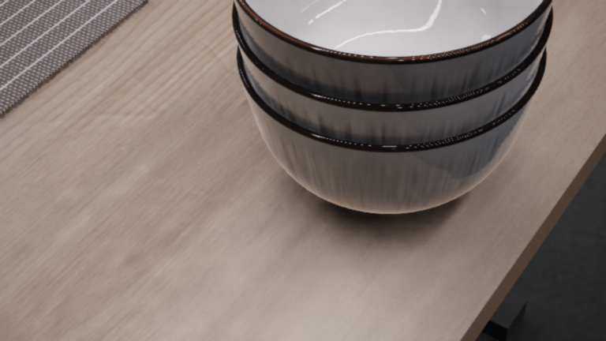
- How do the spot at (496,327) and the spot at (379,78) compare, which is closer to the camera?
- Comparing how far the spot at (496,327) and the spot at (379,78) are from the camera, the nearer is the spot at (379,78).
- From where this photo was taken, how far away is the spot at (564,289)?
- The camera is separated from the spot at (564,289) by 118.4 cm.
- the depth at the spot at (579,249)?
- In camera coordinates, the spot at (579,249) has a depth of 122.7 cm.
